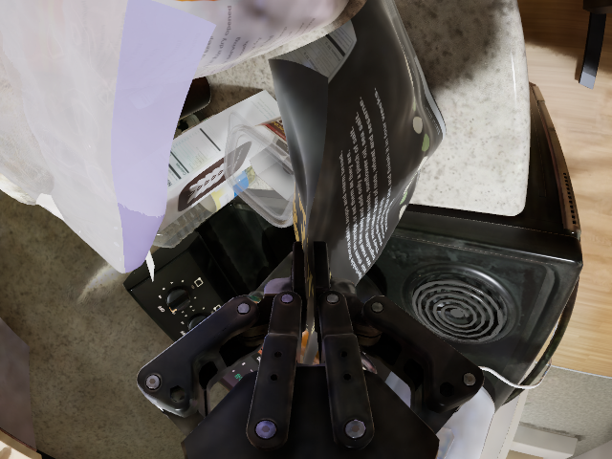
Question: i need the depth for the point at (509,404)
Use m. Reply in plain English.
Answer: Relative to the camera, the point at (509,404) sits at a depth of 1.199 metres.

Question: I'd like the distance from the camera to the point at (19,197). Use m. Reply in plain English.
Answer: The point at (19,197) lies at roughly 0.149 metres from the camera.

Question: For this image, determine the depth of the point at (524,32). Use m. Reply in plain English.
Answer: The z-distance from the camera to the point at (524,32) is 0.612 metres.

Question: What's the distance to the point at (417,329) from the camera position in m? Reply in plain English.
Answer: The point at (417,329) appears at a camera distance of 0.102 metres.

